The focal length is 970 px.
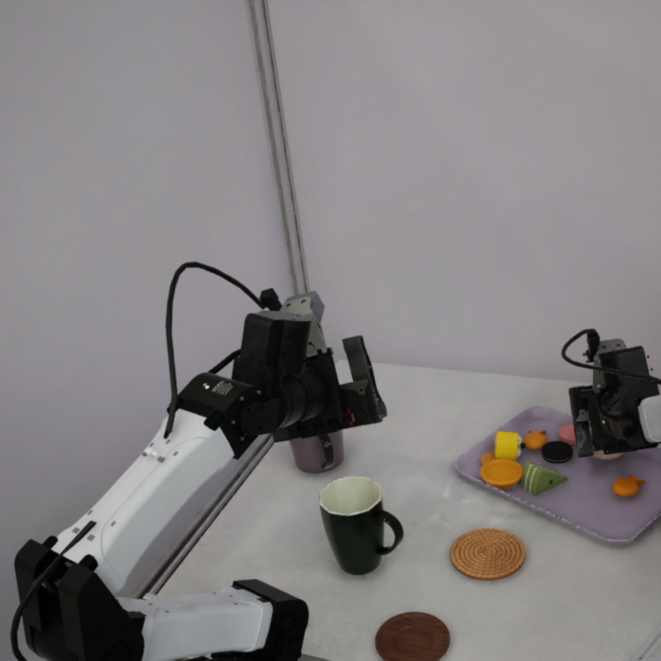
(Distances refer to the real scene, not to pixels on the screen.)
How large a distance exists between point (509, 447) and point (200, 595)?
2.043 feet

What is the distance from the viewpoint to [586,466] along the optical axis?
4.786 feet

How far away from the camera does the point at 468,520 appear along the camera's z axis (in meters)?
1.385

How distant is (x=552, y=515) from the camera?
1.347m

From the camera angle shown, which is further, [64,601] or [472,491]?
[472,491]

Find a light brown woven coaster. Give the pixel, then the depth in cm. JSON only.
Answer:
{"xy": [481, 563], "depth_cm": 129.1}

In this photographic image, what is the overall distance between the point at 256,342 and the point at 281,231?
0.783 meters

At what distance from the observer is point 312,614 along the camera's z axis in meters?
1.257

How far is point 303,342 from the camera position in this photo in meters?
1.004

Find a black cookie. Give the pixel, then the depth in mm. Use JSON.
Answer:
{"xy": [553, 453], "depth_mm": 1479}

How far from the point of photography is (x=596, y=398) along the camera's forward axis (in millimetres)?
1375

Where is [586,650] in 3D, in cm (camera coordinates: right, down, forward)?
(30.2, 37.7, 114.4)

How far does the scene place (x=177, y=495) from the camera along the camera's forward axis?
2.964ft

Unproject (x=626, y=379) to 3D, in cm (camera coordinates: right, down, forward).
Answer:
(38.1, 6.3, 125.3)

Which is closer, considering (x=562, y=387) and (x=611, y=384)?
(x=611, y=384)

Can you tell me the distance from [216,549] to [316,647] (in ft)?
0.843

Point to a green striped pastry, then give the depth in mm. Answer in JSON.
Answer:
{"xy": [533, 473], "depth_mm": 1408}

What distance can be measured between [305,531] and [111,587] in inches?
23.11

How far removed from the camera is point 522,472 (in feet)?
4.690

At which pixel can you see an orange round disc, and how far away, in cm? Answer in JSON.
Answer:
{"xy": [505, 472], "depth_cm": 143.5}

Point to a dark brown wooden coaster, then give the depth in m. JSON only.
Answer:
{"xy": [403, 630], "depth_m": 1.208}

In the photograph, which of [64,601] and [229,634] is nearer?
[64,601]
